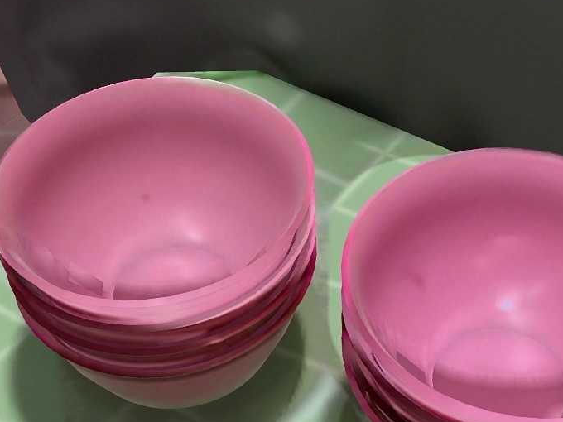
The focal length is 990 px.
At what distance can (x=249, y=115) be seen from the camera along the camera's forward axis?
10.07 inches

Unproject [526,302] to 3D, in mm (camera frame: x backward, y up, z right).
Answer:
(-249, -23, 62)

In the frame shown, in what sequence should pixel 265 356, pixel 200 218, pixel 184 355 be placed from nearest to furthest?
pixel 184 355 < pixel 265 356 < pixel 200 218

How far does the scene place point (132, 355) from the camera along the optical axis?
0.22 meters

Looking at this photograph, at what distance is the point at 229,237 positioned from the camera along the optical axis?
0.888ft

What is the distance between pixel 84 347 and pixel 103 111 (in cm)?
6.6

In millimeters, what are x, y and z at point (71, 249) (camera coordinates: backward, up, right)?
(-260, -10, -55)

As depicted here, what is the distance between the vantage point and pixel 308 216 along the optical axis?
235mm

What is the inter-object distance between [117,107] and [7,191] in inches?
1.52

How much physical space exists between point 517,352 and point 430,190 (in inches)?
1.88

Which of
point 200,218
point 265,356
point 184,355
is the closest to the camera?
point 184,355

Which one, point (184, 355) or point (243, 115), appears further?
point (243, 115)

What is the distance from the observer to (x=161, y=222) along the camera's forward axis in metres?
0.28

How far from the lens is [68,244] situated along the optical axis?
260 mm

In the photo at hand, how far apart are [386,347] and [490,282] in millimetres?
40

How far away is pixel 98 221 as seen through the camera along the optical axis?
0.27 meters

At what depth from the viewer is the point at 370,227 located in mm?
225

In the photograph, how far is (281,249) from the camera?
0.22 m

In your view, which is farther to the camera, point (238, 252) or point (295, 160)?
point (238, 252)

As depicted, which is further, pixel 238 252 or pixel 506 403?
pixel 238 252

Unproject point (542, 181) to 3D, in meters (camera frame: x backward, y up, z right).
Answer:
(-0.237, 0.007, 0.063)

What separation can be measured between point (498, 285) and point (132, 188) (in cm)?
10.1

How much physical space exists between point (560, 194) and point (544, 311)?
0.102ft
